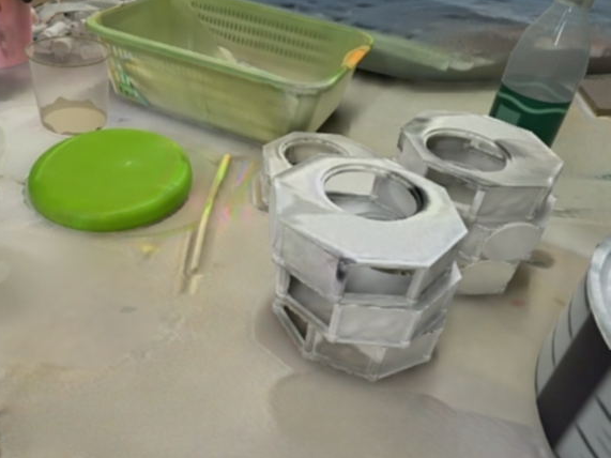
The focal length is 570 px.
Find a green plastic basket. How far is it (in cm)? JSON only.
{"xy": [148, 45], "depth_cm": 58.3}
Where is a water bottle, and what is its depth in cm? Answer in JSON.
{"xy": [548, 100], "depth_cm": 50.6}
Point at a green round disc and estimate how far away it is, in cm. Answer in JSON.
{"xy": [95, 188], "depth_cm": 48.6}
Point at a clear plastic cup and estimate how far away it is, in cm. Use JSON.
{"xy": [64, 87], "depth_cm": 54.8}
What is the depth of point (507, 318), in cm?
43.9
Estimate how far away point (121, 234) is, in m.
0.467
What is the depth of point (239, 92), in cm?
58.0
